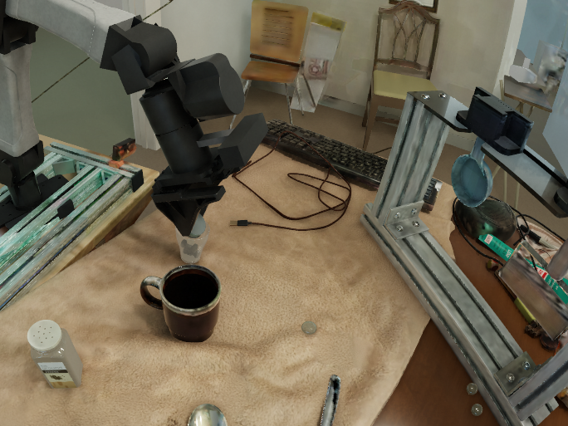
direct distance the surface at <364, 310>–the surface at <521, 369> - 257 millimeters
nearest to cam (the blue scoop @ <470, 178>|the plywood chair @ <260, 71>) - the blue scoop
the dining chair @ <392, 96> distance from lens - 2083 millimeters
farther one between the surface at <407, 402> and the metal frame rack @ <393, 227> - the metal frame rack @ <393, 227>
